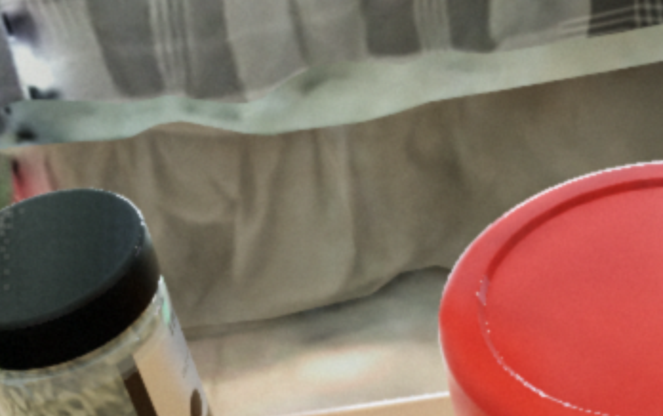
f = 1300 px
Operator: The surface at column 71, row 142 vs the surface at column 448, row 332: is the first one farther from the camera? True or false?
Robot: true
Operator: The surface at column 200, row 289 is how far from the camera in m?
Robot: 1.73
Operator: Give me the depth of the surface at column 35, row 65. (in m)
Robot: 1.43
